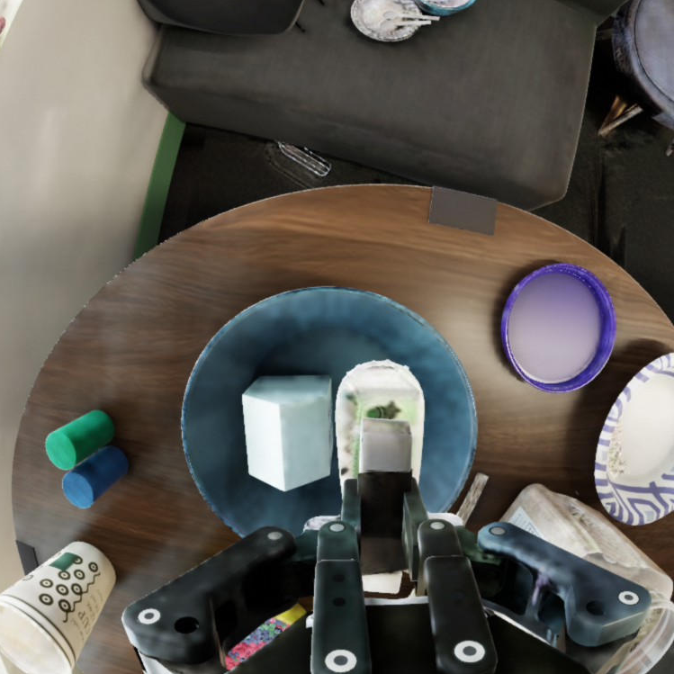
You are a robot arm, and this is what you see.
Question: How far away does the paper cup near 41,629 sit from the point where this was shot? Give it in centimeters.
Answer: 20.3 cm

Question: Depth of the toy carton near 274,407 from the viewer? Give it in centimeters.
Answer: 22.4 cm

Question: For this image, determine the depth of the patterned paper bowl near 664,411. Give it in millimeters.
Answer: 296 mm

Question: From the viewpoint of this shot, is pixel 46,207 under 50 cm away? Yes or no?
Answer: no

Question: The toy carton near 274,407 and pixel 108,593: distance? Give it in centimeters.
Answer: 27.7 cm

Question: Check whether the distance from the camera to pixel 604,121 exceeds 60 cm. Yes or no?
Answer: yes

